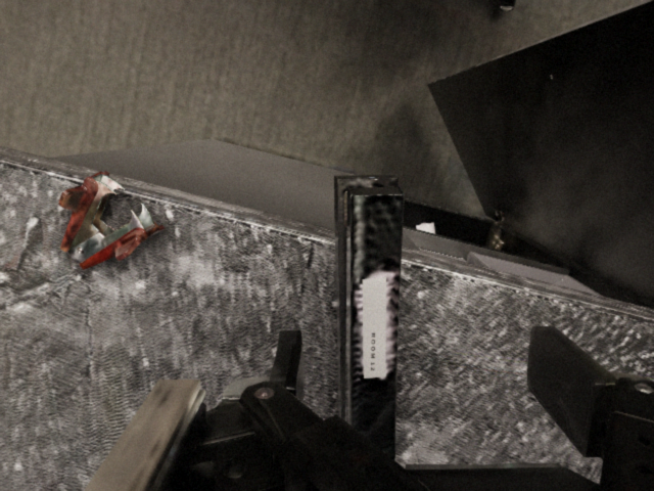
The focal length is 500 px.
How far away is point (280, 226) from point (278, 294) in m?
0.04

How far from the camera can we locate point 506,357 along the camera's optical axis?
1.053ft

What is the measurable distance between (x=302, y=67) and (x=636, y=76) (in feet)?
2.65

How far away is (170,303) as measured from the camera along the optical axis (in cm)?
30.7

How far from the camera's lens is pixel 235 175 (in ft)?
1.89

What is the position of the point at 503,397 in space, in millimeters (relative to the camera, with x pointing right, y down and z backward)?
(115, 99, -328)

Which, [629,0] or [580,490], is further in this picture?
[629,0]

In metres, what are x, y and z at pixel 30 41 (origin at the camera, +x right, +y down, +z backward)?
(-0.635, -0.436, -1.070)

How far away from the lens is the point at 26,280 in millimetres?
302

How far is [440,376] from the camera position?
0.32m

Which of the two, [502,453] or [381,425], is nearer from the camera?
[381,425]

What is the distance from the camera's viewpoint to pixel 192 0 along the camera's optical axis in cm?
105.9

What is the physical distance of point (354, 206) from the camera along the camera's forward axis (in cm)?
23.8

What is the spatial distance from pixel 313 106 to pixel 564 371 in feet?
3.41

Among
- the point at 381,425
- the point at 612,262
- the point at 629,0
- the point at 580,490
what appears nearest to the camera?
the point at 580,490

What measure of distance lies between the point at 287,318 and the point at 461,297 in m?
0.11

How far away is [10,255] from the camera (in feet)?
0.98
